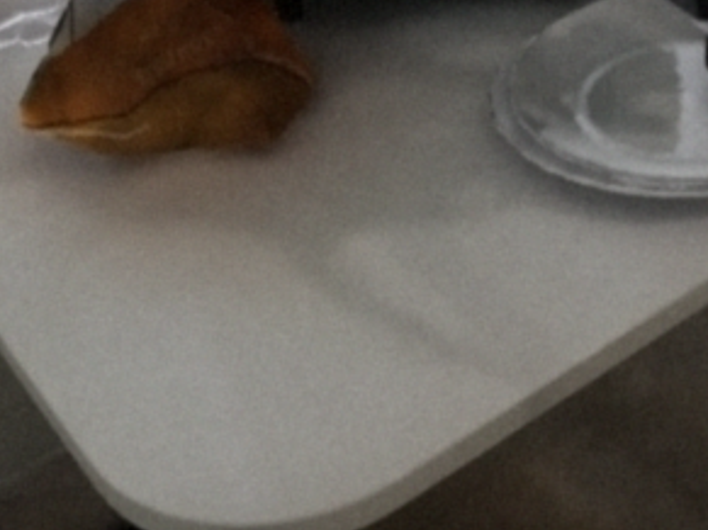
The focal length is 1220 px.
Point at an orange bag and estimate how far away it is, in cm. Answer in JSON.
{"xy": [156, 66], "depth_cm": 59.4}
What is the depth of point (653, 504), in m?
1.303
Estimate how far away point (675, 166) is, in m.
0.527
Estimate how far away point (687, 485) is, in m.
1.319
